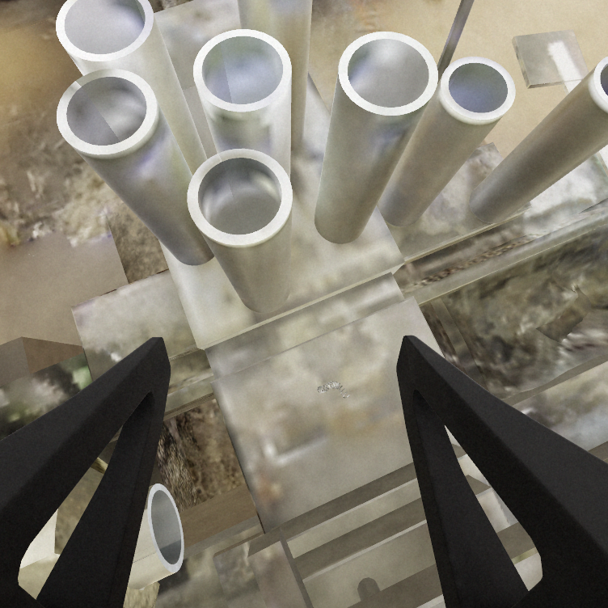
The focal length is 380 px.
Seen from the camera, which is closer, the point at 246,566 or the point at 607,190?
the point at 246,566

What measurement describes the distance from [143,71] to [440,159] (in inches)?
7.79

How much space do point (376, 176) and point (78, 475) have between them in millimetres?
202

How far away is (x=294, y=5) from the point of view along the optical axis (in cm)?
20.6

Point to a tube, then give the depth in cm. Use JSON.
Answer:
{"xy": [245, 213], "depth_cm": 21.5}

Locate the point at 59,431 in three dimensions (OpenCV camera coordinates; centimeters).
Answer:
(-4.1, 2.1, 6.4)

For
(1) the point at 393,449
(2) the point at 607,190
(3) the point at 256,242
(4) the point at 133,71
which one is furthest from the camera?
(2) the point at 607,190

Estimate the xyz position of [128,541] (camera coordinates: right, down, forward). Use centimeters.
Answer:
(-4.0, 5.3, 8.7)

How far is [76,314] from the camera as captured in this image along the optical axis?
36.0 cm

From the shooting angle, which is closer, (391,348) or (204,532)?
(391,348)

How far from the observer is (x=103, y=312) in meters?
0.362

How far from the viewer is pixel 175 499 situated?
99.4 centimetres

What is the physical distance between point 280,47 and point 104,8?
0.095 metres

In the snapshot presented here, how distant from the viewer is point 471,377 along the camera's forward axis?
459mm

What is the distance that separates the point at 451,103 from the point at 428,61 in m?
0.065

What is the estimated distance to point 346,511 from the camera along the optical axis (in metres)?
0.275

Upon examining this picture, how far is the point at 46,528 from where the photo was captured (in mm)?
173

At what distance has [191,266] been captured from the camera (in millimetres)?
322
